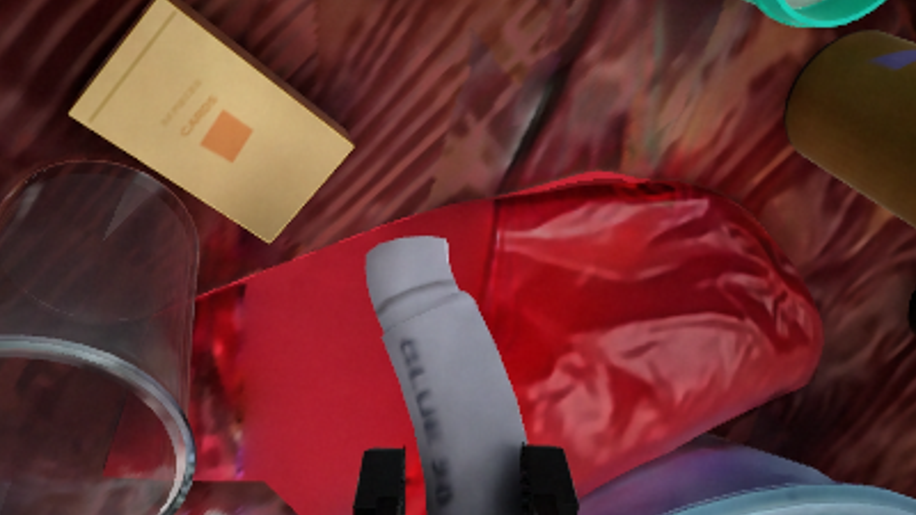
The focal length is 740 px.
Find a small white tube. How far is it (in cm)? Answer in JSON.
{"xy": [466, 509], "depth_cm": 14.8}
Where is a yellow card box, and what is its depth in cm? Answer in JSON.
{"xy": [172, 74], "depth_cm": 26.1}
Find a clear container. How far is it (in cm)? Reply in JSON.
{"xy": [69, 463], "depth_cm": 25.5}
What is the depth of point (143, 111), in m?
0.264
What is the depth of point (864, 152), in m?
0.304
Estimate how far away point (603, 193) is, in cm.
34.9
